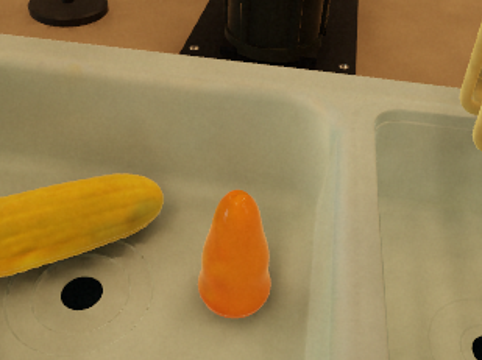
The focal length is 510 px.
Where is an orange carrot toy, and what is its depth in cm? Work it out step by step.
Location: (239, 273)
Opposite edges: (201, 254), (269, 254)
Apparent span = 269 − 201 = 68 px
True span ≈ 2.7 cm
Distance = focal length × true span ÷ apparent span = 510 × 2.7 ÷ 68 = 20.2 cm
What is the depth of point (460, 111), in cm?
23.3
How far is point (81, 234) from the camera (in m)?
0.215
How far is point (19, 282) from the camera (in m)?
0.222
